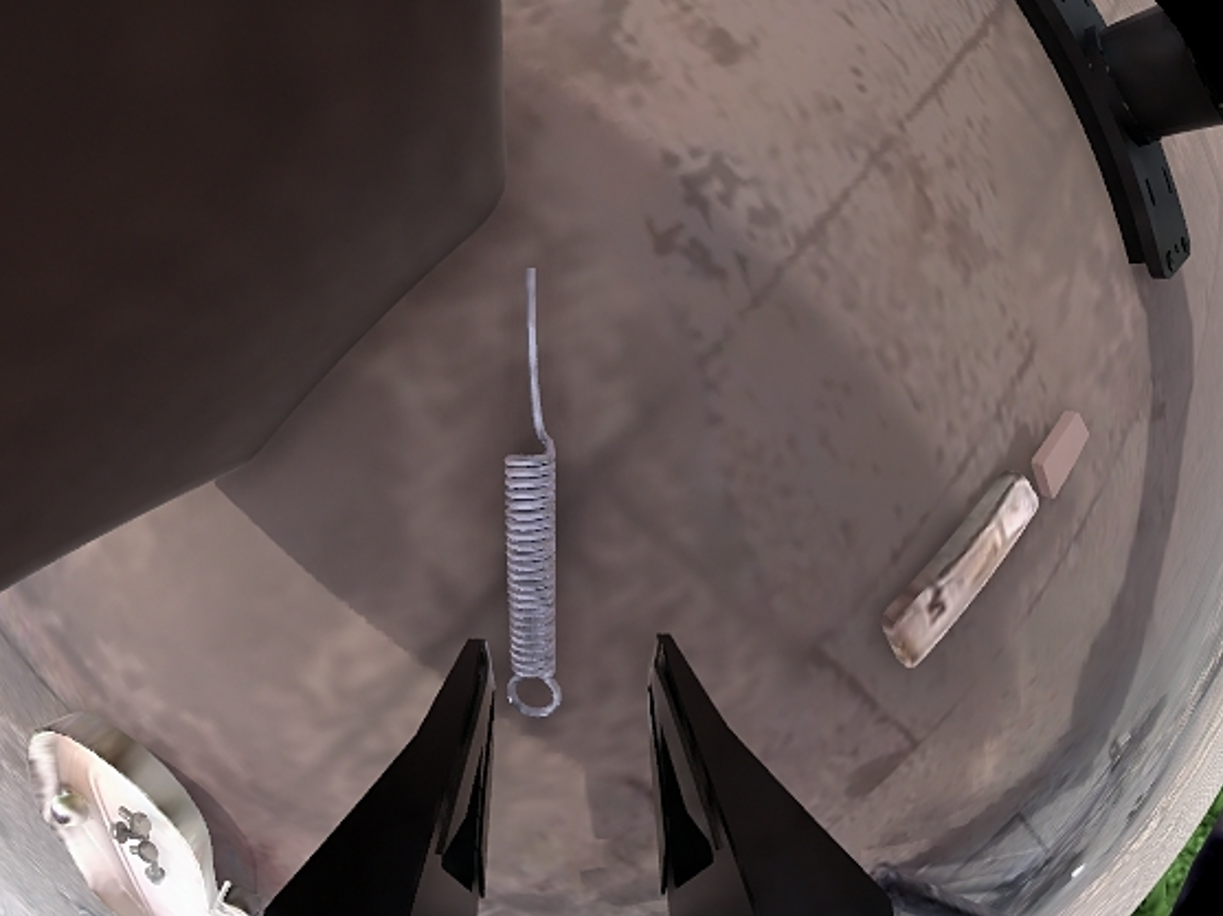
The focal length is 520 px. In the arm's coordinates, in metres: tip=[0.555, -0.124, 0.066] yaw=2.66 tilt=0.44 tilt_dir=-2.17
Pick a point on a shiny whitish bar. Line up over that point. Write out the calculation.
Shiny whitish bar: pixel (954, 578)
Spot straight below the gripper: (565, 603)
Error right in the picture ≈ 0.141 m
Error up in the picture ≈ 0.000 m
Picture right, in the arm's axes = (cos(yaw), sin(yaw)) = (cos(2.66), sin(2.66)) = (-0.886, 0.463)
Picture up, in the arm's axes = (-sin(yaw), cos(yaw)) = (-0.463, -0.886)
Move = error right × picture right + error up × picture up = 0.141 × (-0.886, 0.463) + 0.000 × (-0.463, -0.886) = (-0.125, 0.065) m
Target = tip + move = (0.555, -0.124) + (-0.125, 0.065) = (0.430, -0.059) m
Length of the move = √((-0.125)² + 0.065²) = 0.141 m
Lined up before moving (within 0.02 m)? 0.141 ≥ 0.02, so no
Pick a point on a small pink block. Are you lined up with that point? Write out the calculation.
Small pink block: pixel (1048, 479)
Spot straight below the gripper: (565, 603)
Error right in the picture ≈ 0.198 m
Error up in the picture ≈ 0.036 m
Picture right, in the arm's axes = (cos(yaw), sin(yaw)) = (cos(2.66), sin(2.66)) = (-0.886, 0.463)
Picture up, in the arm's axes = (-sin(yaw), cos(yaw)) = (-0.463, -0.886)
Move = error right × picture right + error up × picture up = 0.198 × (-0.886, 0.463) + 0.036 × (-0.463, -0.886) = (-0.192, 0.060) m
Target = tip + move = (0.555, -0.124) + (-0.192, 0.060) = (0.363, -0.064) m
Length of the move = √((-0.192)² + 0.060²) = 0.201 m
Lined up (within 0.02 m)? 0.201 ≥ 0.02, so no
